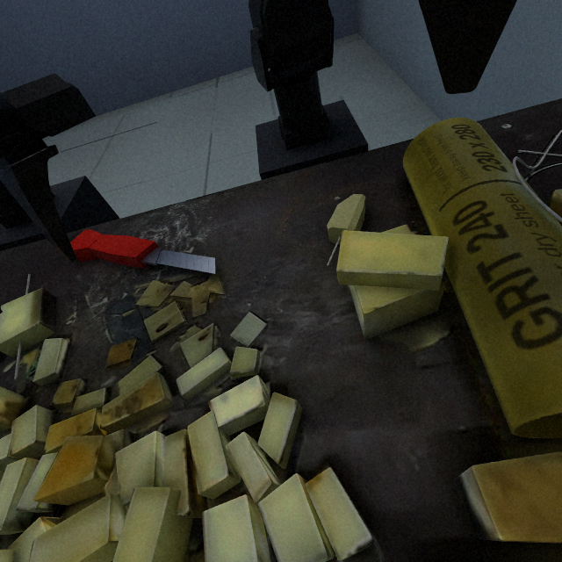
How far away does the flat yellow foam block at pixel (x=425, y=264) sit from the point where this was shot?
19.8 cm.
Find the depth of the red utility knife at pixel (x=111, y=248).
34.7 cm.
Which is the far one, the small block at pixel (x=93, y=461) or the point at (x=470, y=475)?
The small block at pixel (x=93, y=461).
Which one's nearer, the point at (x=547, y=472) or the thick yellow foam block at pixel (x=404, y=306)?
The point at (x=547, y=472).
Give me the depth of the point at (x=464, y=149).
23.9 cm.
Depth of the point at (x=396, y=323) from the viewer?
22.8 cm.
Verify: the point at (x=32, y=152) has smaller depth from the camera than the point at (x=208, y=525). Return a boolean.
False
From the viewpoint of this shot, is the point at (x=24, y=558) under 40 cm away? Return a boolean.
True
